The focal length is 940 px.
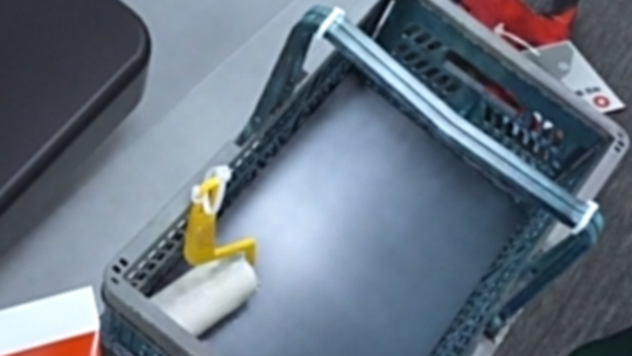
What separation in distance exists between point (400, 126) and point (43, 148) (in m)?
0.599

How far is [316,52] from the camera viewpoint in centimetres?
60.4

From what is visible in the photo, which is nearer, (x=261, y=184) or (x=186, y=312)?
(x=186, y=312)

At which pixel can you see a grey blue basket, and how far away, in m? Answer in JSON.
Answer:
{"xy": [351, 152], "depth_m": 0.736}

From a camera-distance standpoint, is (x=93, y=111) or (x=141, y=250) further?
(x=93, y=111)

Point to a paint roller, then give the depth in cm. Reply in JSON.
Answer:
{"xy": [235, 279], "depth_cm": 63.7}

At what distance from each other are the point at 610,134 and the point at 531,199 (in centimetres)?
18.1

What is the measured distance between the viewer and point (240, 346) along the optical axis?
0.660 meters

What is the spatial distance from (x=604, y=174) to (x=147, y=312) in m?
0.305

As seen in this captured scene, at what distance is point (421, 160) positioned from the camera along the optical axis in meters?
0.749

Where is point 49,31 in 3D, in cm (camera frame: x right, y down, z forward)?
(-35.2, -19.5, 125.5)

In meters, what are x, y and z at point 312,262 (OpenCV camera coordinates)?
(-0.003, 0.062, 0.695)

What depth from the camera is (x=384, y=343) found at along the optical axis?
68.5 cm

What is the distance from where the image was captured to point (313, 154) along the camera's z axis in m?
0.728

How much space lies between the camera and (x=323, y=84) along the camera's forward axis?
0.695 metres

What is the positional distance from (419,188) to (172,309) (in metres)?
0.225

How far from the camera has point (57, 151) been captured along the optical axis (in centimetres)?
120.4

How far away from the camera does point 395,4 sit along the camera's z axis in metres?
0.665

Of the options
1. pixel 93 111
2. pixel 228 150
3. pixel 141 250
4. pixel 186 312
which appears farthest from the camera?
pixel 93 111
